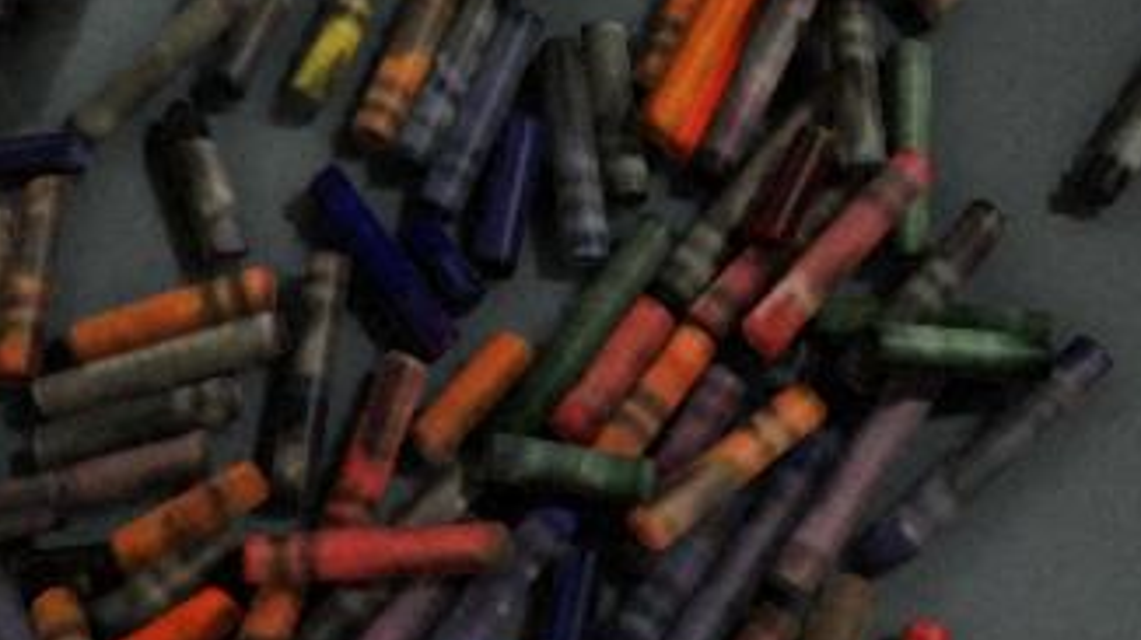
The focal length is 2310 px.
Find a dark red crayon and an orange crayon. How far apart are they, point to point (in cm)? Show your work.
Dark red crayon: at (775, 222), depth: about 40.3 cm
Orange crayon: at (680, 75), depth: about 41.5 cm
Offset in the image plane: about 3.0 cm
Depth offset = 41.5 - 40.3 = 1.2 cm
Straight-line distance = sqrt(offset in the image plane^2 + depth offset^2) = sqrt(3.0^2 + 1.2^2) = 3.2 cm
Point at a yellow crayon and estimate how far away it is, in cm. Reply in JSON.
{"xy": [337, 43], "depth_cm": 42.9}
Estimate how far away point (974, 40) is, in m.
0.433
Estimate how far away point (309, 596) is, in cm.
39.6
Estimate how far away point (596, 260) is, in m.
0.412
